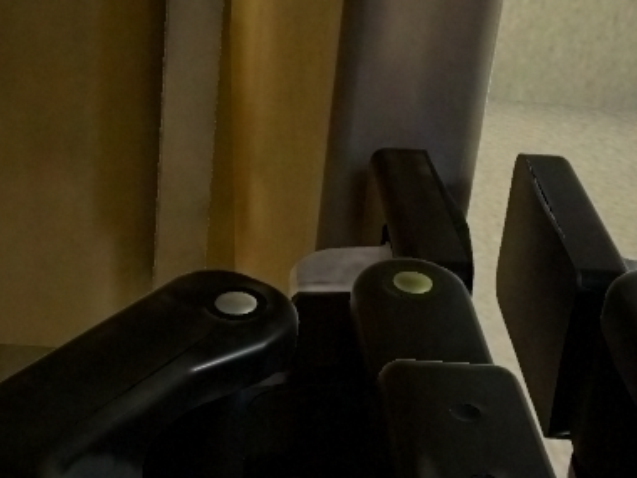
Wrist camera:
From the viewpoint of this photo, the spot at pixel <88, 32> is 40.8 cm away.
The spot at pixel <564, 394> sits 14.6 cm from the camera.
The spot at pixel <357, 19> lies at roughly 16.5 cm from the camera.
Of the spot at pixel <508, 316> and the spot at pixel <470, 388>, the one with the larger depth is the spot at pixel <508, 316>.
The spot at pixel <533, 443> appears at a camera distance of 9.8 cm.
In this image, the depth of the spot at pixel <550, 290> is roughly 15.1 cm.
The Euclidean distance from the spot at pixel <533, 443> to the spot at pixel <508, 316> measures 7.5 cm.
